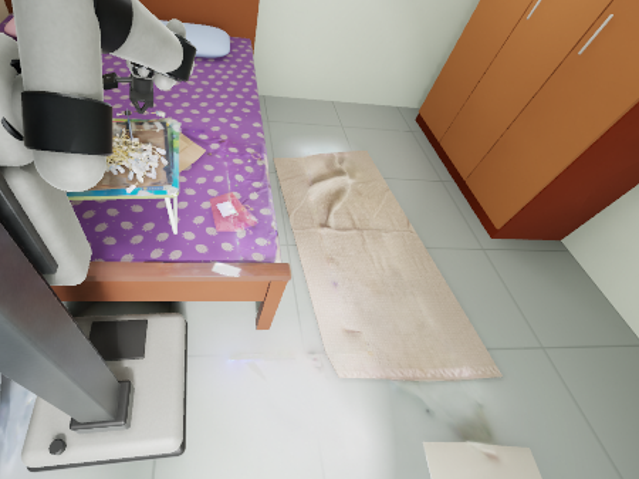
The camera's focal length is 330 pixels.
- From the camera, how far is the small table located at [173, 140]? In m, please.
- 1.02 m.
- Depth of pixel [159, 226] from the viewer? In m, please.
- 1.11 m.
- Now determine: pixel [345, 411] or the beige blanket located at [406, 324], which is farther from the camera?
- The beige blanket located at [406, 324].
- Camera-to-pink plastic bag located at [242, 215] range? In m, please.
- 1.24 m.
- distance camera pixel [527, 390]
In m, please.
- 1.69 m.
